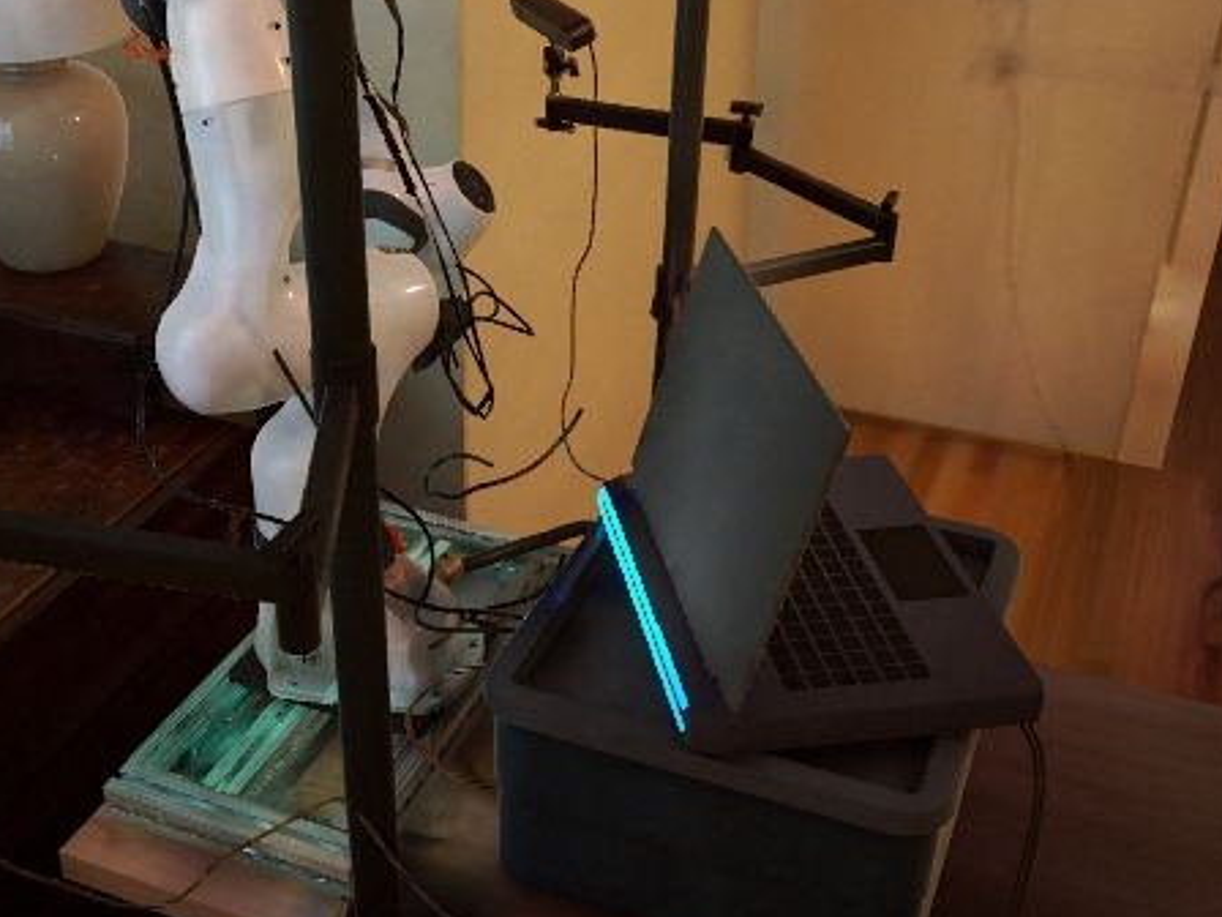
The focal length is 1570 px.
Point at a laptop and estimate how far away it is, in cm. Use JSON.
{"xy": [795, 549], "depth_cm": 105.6}
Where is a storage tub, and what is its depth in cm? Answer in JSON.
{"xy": [765, 882], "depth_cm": 118.2}
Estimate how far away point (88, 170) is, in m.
1.920
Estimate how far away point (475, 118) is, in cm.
204.8
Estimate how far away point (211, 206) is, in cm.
128.4
